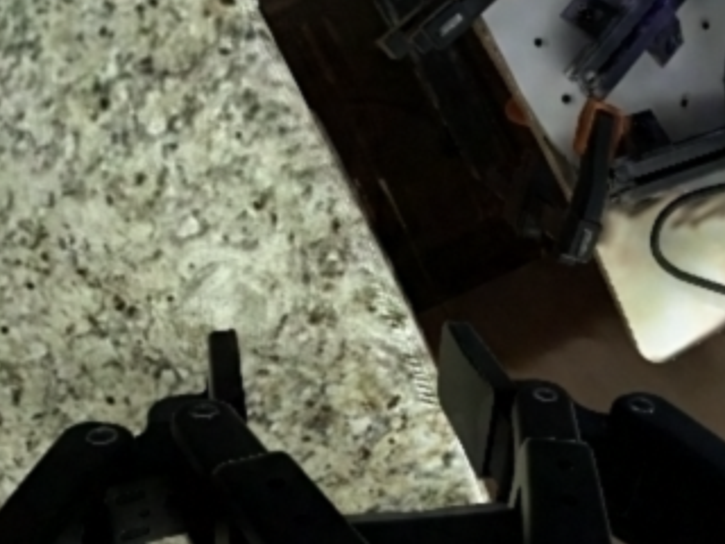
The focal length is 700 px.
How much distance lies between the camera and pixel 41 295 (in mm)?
361

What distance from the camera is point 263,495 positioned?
90 mm

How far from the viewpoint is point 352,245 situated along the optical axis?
370mm

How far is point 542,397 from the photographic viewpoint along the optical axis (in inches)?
5.12

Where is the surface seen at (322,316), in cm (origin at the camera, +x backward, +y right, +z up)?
(-38.0, -2.1, -2.4)

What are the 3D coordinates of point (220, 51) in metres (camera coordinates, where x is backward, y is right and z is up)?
(-0.333, -0.067, 0.110)

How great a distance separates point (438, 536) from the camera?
9.4cm

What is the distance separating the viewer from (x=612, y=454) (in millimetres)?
125

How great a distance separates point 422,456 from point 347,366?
0.252 feet

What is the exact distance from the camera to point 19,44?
31.9 cm

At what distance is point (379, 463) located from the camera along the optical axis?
0.411 meters

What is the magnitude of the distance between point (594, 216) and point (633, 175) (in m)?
0.038

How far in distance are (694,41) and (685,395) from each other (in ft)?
1.310

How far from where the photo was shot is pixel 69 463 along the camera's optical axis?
101mm

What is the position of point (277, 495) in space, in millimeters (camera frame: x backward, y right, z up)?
(-90, -11, -30)
